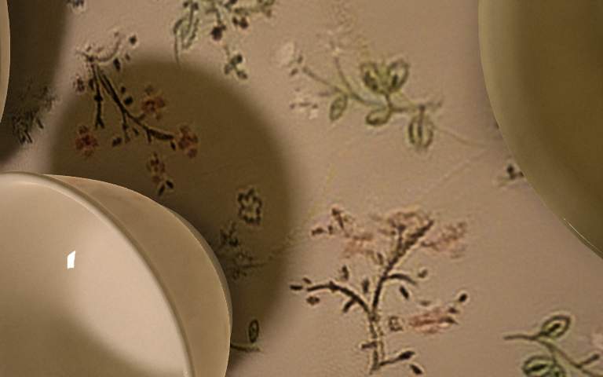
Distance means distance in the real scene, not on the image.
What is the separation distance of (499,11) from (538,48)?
0.039ft

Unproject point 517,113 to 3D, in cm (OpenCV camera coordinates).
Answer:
(4.0, -1.4, 11.4)

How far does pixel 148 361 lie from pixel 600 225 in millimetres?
163

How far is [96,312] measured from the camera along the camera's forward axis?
0.742ft

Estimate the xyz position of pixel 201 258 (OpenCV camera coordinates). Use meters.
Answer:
(-0.030, 0.021, 0.181)

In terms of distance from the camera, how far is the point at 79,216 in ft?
0.701

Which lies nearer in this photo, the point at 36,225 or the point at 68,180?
the point at 68,180

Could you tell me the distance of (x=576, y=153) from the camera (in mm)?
117

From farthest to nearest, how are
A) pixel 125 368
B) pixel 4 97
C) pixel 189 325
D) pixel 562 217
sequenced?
1. pixel 125 368
2. pixel 4 97
3. pixel 189 325
4. pixel 562 217

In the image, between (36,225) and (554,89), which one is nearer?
(554,89)

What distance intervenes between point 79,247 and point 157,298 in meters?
0.036

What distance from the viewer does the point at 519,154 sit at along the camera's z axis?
0.114 metres

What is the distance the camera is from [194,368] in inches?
6.10

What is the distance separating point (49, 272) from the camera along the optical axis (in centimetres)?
22.4

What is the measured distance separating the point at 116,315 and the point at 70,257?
0.027 metres

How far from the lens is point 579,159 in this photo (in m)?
0.117

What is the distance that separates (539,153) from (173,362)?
15.0cm

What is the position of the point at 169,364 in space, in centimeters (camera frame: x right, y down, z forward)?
(-4.6, 6.2, 21.5)

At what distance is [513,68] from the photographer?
11.4cm

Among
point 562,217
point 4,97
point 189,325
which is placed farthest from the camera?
point 4,97

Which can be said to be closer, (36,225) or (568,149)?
(568,149)

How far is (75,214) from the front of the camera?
0.213 m
